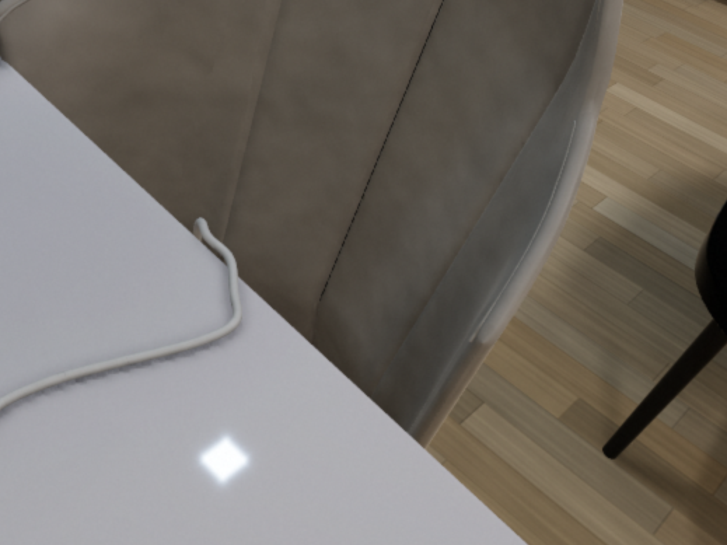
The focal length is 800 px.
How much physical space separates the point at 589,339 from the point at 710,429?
26.3 centimetres

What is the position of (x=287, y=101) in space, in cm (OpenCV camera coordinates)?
(-7.7, -17.3, 80.3)

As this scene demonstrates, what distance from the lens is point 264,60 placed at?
2.618ft

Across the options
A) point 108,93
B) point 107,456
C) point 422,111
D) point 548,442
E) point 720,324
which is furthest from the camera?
point 548,442

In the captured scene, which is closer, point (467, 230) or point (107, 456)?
point (107, 456)

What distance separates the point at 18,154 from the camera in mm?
624

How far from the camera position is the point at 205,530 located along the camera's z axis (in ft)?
1.42

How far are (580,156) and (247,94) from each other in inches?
15.11

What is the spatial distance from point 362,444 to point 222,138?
1.503 ft

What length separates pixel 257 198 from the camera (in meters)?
0.85

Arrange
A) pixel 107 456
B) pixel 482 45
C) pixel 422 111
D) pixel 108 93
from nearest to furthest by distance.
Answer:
pixel 107 456 → pixel 482 45 → pixel 422 111 → pixel 108 93

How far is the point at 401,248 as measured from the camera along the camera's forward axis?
0.76m

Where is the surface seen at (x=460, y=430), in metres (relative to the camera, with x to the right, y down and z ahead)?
(0.165, 0.269, 1.383)

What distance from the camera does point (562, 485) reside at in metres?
1.33

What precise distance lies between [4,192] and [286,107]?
305mm

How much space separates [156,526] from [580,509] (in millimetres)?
1019

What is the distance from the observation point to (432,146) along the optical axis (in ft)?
2.37

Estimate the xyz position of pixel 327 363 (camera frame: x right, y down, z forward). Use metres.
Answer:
(-0.023, 0.058, 0.518)

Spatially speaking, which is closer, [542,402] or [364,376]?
[364,376]

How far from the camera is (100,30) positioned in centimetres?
73.8

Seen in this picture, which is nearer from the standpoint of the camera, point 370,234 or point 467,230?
point 467,230

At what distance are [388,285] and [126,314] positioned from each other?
0.31 m

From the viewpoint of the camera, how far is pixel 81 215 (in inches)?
23.06
